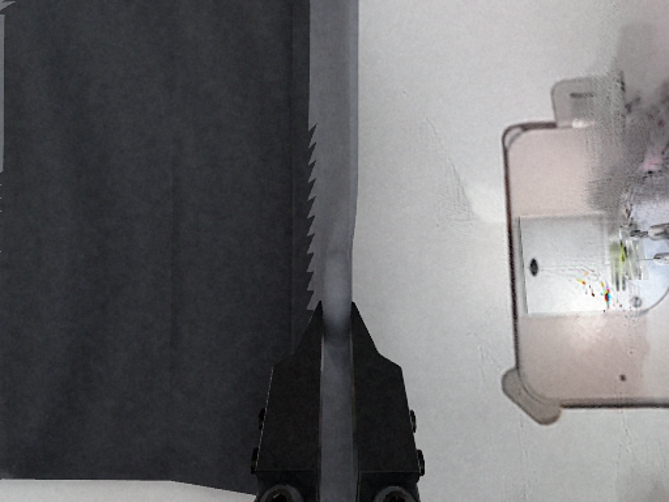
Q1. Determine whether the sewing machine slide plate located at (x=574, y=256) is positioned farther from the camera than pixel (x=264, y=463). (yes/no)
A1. yes

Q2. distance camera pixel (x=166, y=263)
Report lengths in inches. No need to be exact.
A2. 9 inches

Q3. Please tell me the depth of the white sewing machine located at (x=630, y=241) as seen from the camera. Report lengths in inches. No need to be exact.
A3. 9 inches

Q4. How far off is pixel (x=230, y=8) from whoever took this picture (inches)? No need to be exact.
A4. 9 inches

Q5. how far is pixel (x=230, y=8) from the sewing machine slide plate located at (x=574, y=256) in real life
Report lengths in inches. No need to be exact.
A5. 11 inches

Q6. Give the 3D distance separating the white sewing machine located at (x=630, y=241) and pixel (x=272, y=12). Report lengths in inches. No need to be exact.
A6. 11 inches

